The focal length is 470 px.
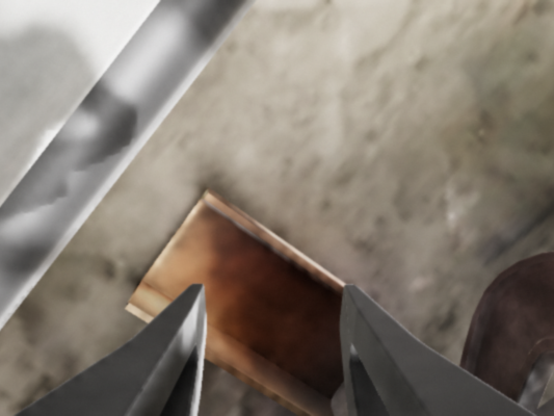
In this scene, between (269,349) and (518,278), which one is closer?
(518,278)

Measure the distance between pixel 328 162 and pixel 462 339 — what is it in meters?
0.14

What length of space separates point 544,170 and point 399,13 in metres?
0.13

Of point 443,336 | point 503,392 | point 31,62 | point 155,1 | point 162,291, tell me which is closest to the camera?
point 31,62

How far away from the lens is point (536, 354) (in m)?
0.16

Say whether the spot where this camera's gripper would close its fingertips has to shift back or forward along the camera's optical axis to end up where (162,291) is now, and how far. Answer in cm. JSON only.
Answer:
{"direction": "forward", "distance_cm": 13.0}

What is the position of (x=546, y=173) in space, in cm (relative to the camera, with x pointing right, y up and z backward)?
(16.0, 2.1, -27.8)

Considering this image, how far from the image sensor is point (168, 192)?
247 mm

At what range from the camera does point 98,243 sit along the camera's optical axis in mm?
245

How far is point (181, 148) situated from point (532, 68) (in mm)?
204

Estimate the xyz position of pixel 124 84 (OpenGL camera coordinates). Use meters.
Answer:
(-0.042, 0.034, -0.130)

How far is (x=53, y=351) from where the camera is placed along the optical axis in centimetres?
24.8

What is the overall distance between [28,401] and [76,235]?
0.09 metres

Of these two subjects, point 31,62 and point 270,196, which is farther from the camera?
point 270,196

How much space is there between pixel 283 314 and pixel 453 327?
4.17 inches

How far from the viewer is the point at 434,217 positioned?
27.1cm

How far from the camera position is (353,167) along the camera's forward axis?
260 millimetres

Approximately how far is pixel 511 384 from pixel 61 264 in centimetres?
21.3

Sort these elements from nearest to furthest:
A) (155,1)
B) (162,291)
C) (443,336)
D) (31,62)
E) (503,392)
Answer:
(31,62) < (155,1) < (503,392) < (162,291) < (443,336)

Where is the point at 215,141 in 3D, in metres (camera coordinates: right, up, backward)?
(-0.032, 0.035, -0.247)

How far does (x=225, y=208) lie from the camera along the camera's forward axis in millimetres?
221

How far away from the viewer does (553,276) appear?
0.17 m

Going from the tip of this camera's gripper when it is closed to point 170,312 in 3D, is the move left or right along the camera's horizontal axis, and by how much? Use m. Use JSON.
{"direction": "left", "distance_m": 0.020}

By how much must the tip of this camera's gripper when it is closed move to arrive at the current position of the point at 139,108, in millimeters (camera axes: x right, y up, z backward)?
(-39, 53, -20)

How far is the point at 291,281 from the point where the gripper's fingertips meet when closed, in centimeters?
14.2

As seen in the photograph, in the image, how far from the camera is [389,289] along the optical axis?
0.27 metres

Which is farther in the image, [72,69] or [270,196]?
[270,196]
